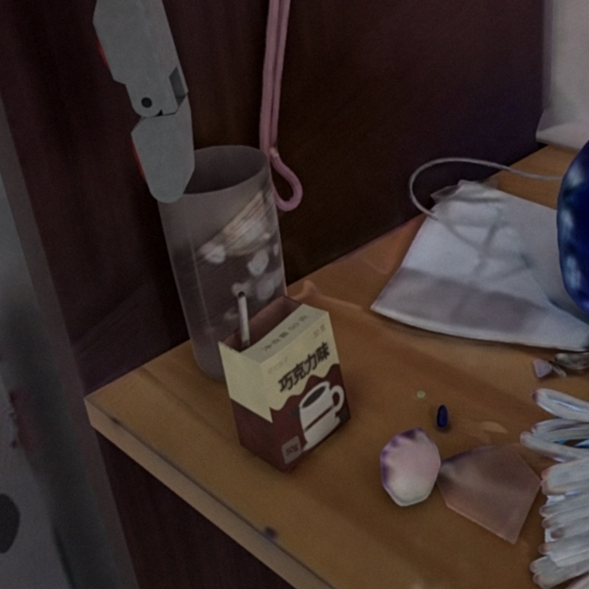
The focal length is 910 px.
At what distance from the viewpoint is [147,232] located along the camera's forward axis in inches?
26.37

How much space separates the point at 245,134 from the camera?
70.1 cm

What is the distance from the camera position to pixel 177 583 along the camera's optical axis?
32.18 inches

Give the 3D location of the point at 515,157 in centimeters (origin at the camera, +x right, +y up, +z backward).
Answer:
(23.5, 14.5, -96.2)

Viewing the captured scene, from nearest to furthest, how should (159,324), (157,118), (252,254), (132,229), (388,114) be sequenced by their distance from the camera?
(157,118), (252,254), (132,229), (159,324), (388,114)

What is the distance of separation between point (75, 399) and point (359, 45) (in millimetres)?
365

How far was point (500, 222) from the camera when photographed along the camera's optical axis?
79.6 centimetres

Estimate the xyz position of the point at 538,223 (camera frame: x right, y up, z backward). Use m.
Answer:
(0.212, 0.062, -0.791)

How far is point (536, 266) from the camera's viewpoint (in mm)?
730

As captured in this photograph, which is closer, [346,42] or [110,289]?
[110,289]

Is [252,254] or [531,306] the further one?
[531,306]

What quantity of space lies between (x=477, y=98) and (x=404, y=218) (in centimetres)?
14.1

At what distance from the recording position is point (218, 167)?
0.66 metres

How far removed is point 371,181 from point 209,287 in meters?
0.25

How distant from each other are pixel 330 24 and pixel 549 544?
0.44 meters

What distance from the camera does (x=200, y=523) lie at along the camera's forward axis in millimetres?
812

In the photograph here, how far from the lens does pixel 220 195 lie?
1.925 ft

